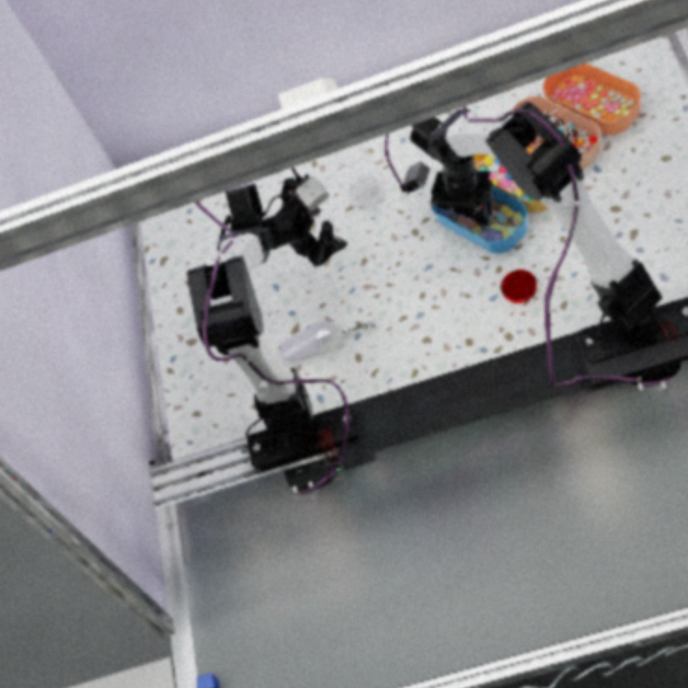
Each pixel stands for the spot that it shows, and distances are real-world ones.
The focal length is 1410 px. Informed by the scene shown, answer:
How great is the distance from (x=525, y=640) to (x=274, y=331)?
781 mm

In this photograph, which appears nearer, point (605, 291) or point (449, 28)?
point (605, 291)

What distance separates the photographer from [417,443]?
2441mm

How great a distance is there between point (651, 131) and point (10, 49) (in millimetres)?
1180

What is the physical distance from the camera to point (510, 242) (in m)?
2.57

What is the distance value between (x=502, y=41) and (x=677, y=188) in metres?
1.17

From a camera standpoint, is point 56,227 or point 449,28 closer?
point 56,227

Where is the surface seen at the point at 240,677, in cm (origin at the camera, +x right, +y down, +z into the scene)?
(-17.0, 55.0, 230.5)

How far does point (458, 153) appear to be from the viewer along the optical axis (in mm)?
2381

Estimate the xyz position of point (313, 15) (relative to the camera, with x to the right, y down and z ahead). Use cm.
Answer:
(-6.0, -63.4, 275.2)

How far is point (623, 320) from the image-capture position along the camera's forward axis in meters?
2.33

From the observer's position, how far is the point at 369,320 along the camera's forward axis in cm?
260.8

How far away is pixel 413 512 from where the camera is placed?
2.37 meters

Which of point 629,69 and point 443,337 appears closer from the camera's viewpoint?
point 443,337

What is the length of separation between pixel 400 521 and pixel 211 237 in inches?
30.30

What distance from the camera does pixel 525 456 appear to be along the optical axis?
2370 mm

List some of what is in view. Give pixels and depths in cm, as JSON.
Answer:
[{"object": "blue box", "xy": [508, 244], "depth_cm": 257.6}, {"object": "silver metal scoop", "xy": [294, 350], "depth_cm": 259.7}, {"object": "orange box", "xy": [605, 79], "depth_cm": 271.0}, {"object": "clear jar", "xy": [361, 181], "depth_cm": 267.6}]

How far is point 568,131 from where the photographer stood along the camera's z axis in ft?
8.84
